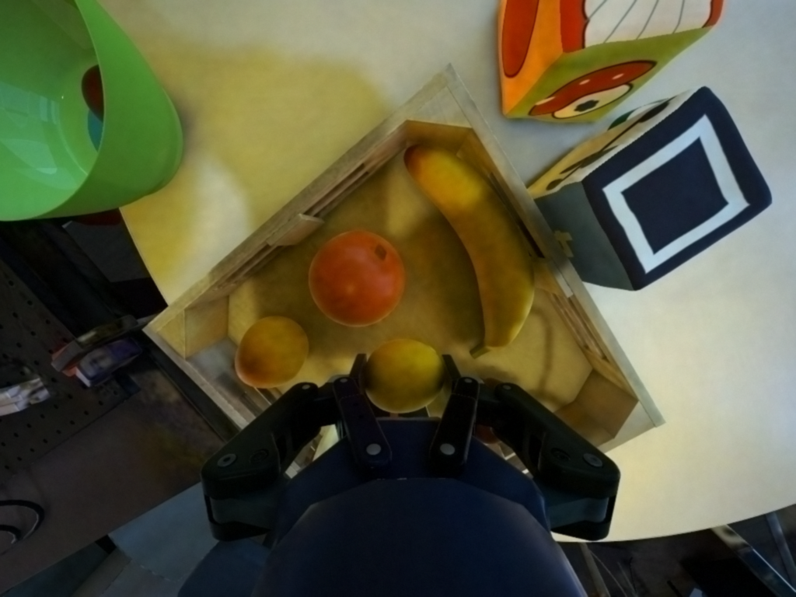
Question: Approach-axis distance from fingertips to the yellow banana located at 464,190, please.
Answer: around 11 millimeters

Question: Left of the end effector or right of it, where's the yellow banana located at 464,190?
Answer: right

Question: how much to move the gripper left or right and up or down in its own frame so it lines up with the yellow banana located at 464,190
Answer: right: 42 millimeters, up: 122 millimeters

